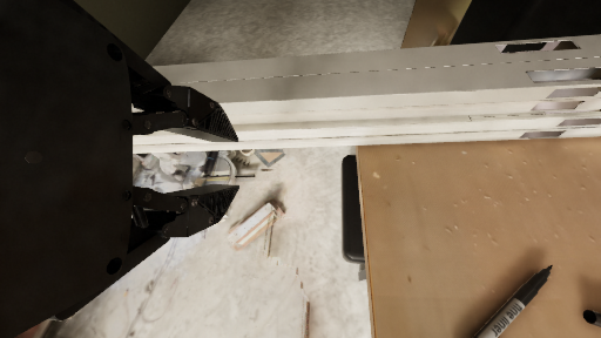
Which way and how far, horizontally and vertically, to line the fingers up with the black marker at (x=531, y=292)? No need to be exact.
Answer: Right by 0.29 m / down by 0.12 m.
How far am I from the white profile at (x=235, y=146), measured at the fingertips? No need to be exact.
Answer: About 0.13 m.
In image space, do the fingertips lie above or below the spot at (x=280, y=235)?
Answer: Above.
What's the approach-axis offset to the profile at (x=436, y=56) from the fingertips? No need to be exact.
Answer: About 0.10 m.
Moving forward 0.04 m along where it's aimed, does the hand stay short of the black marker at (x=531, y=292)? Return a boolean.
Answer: False
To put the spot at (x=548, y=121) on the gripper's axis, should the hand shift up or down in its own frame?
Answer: Up.
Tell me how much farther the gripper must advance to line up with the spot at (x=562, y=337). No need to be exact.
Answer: About 0.02 m.
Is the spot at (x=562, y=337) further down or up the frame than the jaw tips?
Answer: Down.
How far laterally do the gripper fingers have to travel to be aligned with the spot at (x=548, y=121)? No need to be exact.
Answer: Right by 0.37 m.
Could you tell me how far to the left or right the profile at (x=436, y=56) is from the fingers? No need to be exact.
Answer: Right by 0.24 m.
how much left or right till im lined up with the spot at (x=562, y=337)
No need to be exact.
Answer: Right by 0.30 m.
